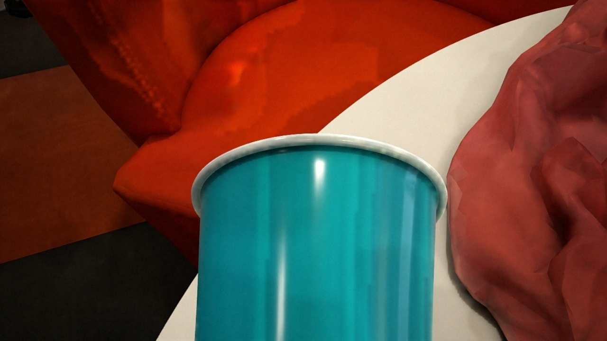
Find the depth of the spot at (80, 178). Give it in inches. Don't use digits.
Forty-six inches.
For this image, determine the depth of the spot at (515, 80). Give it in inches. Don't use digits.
Ten inches.
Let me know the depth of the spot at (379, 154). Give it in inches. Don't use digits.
Six inches.
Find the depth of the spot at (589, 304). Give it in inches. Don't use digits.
Eight inches.
